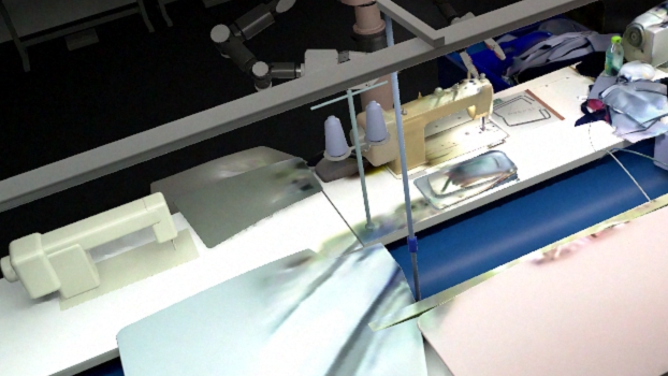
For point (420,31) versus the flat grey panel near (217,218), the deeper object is the flat grey panel near (217,218).
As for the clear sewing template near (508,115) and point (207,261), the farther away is the clear sewing template near (508,115).
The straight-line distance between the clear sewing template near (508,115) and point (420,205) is 0.61 m.
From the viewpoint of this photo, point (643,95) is 2.63 m away.
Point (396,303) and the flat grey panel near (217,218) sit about 0.77 m from each other.
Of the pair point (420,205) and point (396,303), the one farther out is point (420,205).
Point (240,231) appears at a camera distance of 2.42 m.
